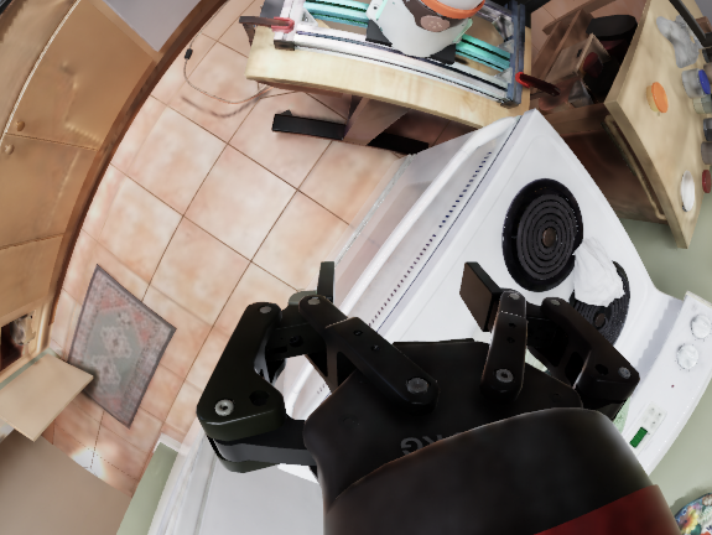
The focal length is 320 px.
[request] From the camera, how far is the surface at (593, 473)?
a. 12.1 cm
b. 1.5 cm
c. 3.1 cm
d. 6.1 cm
[reply] c
[request] From the camera, how far is the white paper towel at (598, 290)?
a. 24.5 cm
b. 167.6 cm
c. 46.6 cm
d. 88.3 cm
[reply] c
[request] From the camera, how far is the surface at (541, 328)?
a. 12.3 cm
b. 22.8 cm
[reply] a
[request] From the camera, how far is the surface at (613, 129)?
a. 52.7 cm
b. 110.0 cm
[reply] a
[request] From the camera, how far is the surface at (509, 60)?
a. 15.3 cm
b. 52.1 cm
c. 8.3 cm
d. 28.2 cm
[reply] b
[request] From the camera, how far is the surface at (368, 431)?
a. 25.3 cm
b. 13.3 cm
c. 7.0 cm
d. 3.6 cm
[reply] c
[request] I want to know how far the surface at (552, 512) is from the camera.
[reply] 2.7 cm.
